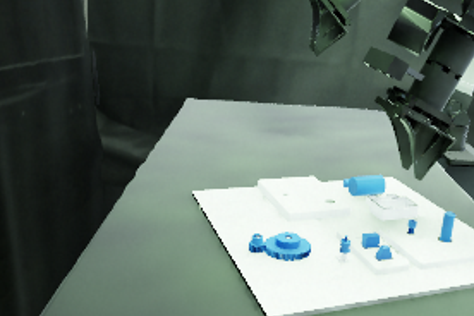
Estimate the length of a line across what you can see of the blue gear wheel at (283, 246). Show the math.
Real size: about 6.1 cm
Endpoints: (264, 246), (310, 246)
Size in the image = 310 - 264 = 46 px
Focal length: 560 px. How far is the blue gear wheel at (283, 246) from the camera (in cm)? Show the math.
Depth = focal length * real size / size in the image = 560 * 6.1 / 46 = 74.3 cm
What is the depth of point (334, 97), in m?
2.228
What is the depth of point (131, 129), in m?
2.163
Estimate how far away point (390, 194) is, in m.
0.949
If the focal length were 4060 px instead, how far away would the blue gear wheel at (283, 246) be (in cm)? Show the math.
Depth = focal length * real size / size in the image = 4060 * 6.1 / 46 = 538.4 cm
